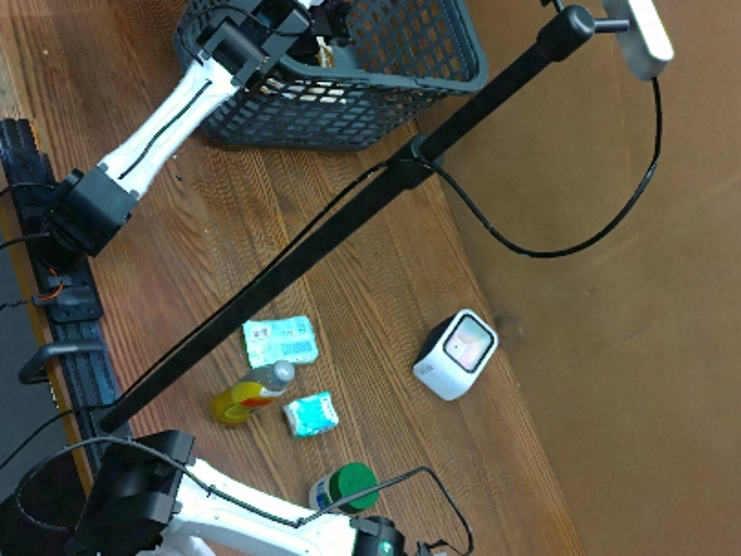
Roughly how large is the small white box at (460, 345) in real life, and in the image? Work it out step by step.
Actual span: about 13.9 cm
Edges: (428, 386), (481, 320)
Apparent span = sqrt((481 - 428)^2 + (386 - 320)^2) = 85 px
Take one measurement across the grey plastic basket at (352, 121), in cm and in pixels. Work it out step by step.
Actual span: about 46.6 cm
Edges: (211, 137), (466, 5)
Apparent span = sqrt((466 - 211)^2 + (137 - 5)^2) = 287 px
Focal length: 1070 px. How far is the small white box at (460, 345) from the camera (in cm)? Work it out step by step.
Depth = focal length * actual span / apparent span = 1070 * 13.9 / 85 = 175.0 cm
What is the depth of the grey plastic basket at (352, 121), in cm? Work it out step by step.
Depth = focal length * actual span / apparent span = 1070 * 46.6 / 287 = 173.7 cm
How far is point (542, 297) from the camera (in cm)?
180.5
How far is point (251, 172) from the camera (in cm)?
169.0
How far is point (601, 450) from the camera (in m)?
1.756
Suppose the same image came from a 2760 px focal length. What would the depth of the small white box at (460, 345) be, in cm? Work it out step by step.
Depth = focal length * actual span / apparent span = 2760 * 13.9 / 85 = 451.3 cm
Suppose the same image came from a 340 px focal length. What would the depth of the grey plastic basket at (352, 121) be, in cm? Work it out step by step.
Depth = focal length * actual span / apparent span = 340 * 46.6 / 287 = 55.2 cm
